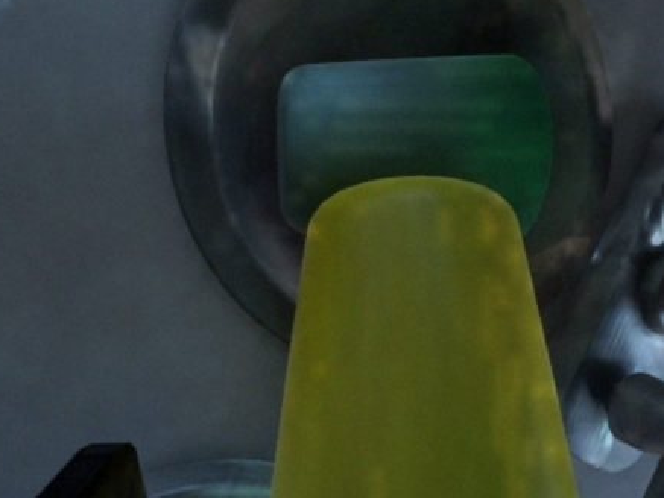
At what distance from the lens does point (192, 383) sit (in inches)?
5.71

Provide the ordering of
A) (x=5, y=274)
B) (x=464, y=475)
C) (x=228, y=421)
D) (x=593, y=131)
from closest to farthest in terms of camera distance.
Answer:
(x=464, y=475) → (x=5, y=274) → (x=228, y=421) → (x=593, y=131)

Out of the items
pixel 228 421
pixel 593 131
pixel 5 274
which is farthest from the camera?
pixel 593 131

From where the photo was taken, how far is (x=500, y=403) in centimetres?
9.2

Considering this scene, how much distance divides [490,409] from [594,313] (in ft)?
0.362

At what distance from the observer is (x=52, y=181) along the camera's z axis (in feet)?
0.421

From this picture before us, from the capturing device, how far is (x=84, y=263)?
133 millimetres

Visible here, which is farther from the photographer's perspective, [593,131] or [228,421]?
[593,131]

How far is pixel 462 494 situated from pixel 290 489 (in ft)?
0.120

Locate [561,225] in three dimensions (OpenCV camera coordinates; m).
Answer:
(0.094, -0.010, 0.186)

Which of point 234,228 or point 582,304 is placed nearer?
point 234,228

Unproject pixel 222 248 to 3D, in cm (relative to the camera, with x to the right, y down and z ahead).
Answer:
(-3.0, 0.0, 14.1)

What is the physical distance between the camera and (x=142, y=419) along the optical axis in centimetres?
14.2

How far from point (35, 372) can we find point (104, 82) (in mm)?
76

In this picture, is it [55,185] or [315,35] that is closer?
[55,185]

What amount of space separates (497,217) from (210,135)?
0.081m

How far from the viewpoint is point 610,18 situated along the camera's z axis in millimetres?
176

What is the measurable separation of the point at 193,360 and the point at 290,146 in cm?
6.9

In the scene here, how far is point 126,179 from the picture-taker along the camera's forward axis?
13.3 cm

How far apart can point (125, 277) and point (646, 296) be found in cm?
18.3

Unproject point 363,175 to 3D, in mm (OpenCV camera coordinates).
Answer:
(10, -23, 146)

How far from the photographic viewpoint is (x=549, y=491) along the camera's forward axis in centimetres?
9.1

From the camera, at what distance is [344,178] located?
0.147 m
